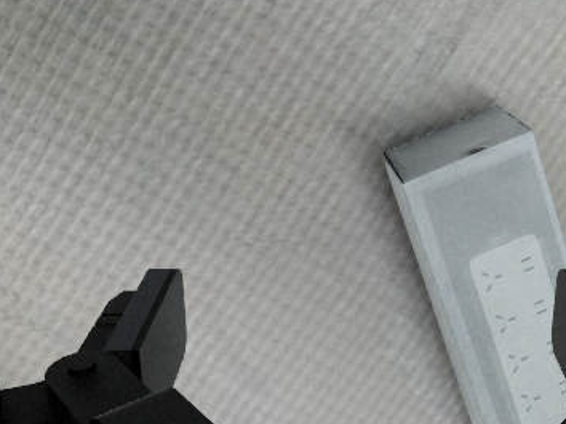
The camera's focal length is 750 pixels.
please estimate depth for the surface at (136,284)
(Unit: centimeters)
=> About 45.2 centimeters from the camera.
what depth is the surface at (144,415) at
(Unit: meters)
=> 0.111 meters from the camera.
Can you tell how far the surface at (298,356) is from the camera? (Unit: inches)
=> Approximately 18.8 inches.
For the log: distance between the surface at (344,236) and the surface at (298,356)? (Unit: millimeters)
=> Somewhere around 84 millimeters.
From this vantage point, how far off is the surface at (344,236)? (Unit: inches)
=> Looks like 17.8 inches.
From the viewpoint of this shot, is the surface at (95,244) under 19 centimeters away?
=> No
